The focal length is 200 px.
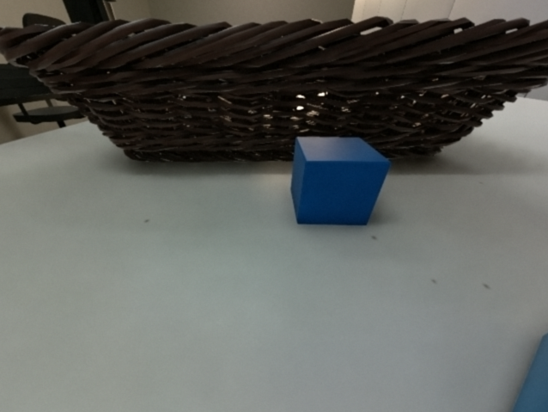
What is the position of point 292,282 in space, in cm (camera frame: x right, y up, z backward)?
(0.5, -2.4, -6.5)

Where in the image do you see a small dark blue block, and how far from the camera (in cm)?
[343,194], 8.0 cm

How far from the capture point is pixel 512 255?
81 mm

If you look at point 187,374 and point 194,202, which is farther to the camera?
point 194,202

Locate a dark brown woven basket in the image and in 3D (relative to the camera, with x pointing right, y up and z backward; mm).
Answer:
(246, 109), at (-16, 52, -108)

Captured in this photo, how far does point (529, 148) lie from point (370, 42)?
7.47 inches

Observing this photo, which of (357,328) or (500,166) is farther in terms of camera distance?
(500,166)

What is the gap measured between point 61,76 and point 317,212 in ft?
0.432

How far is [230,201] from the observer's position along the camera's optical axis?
100mm

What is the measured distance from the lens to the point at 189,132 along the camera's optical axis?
12.1 cm

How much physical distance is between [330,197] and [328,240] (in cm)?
1.7

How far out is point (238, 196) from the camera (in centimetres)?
10.4

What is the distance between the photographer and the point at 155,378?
0.042 m

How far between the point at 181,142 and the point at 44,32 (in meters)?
0.067

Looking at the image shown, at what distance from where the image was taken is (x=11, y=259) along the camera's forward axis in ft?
0.207

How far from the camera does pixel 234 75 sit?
3.63 inches

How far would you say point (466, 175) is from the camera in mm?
135

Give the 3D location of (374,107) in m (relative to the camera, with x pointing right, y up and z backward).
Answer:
(0.054, 0.055, -0.117)

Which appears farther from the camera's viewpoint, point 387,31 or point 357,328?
point 387,31
